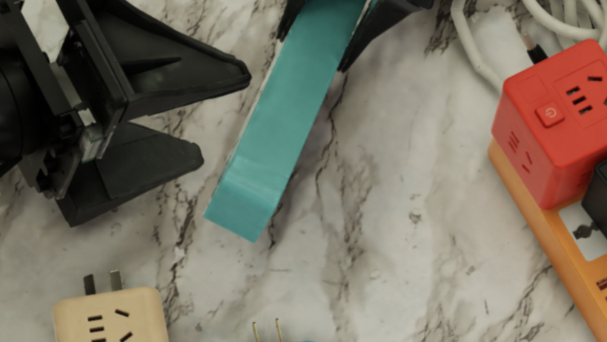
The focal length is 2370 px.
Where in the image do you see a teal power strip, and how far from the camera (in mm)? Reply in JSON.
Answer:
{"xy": [324, 30], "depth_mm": 1268}

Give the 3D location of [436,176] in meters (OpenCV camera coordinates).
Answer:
(0.075, 0.003, 1.344)

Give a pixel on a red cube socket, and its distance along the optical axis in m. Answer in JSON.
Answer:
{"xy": [551, 104], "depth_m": 1.262}

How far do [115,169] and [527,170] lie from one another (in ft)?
0.734

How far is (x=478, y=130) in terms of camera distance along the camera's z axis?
1.357m

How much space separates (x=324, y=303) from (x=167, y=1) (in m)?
0.207

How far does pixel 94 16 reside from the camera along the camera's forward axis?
47.31 inches

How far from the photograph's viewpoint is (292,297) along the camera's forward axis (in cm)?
131.0

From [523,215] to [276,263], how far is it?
0.466 feet

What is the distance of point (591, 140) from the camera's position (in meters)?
1.257

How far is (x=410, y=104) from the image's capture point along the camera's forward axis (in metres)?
1.361

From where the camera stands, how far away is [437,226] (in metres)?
1.331

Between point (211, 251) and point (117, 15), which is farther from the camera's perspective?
point (211, 251)

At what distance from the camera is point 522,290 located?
1.318 meters

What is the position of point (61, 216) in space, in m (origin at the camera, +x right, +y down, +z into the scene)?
(-0.135, 0.026, 1.323)

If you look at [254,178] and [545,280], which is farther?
[545,280]

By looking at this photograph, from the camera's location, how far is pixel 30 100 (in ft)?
3.933

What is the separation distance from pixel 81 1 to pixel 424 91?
261 millimetres

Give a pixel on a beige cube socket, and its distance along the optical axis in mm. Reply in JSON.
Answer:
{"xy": [118, 327], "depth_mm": 1237}

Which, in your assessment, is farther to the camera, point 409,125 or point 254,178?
point 409,125
